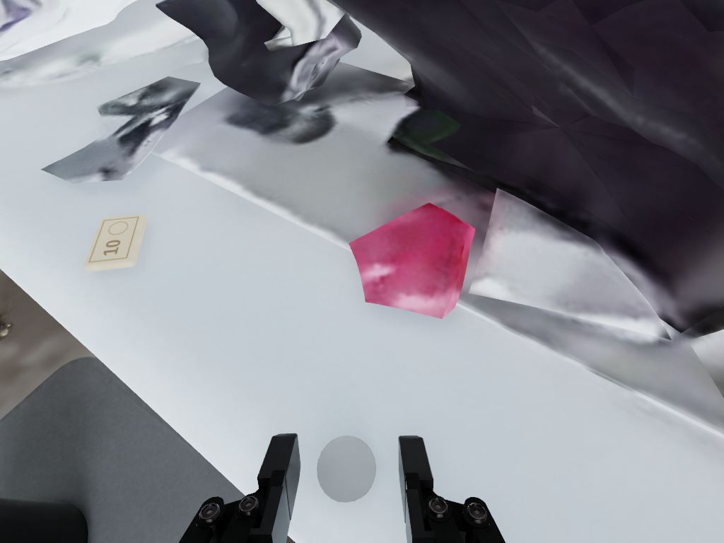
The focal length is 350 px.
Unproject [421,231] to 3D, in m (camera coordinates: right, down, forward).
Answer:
(0.032, -0.022, 0.193)

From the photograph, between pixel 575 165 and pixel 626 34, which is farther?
pixel 575 165

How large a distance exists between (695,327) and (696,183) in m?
0.074

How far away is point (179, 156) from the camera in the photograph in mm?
249

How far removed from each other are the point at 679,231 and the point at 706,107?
88mm

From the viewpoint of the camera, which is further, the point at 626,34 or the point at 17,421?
the point at 17,421

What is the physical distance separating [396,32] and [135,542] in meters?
0.686

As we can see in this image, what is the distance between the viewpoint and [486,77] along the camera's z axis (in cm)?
19.1

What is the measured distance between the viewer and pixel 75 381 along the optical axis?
0.632 m

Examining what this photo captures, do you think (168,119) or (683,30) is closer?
(683,30)

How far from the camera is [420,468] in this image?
108 millimetres

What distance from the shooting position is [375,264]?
182 millimetres

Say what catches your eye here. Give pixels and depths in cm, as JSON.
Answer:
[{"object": "grey disc", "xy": [345, 474], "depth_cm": 13.6}, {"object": "beige rectangular slip", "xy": [112, 241], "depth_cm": 19.9}]

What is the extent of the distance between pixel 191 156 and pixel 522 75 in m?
0.212

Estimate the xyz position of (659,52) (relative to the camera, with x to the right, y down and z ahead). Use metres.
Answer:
(0.095, -0.070, 0.114)

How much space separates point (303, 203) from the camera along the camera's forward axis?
221 mm

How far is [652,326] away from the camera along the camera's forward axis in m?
0.156

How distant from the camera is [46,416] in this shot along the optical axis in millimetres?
597
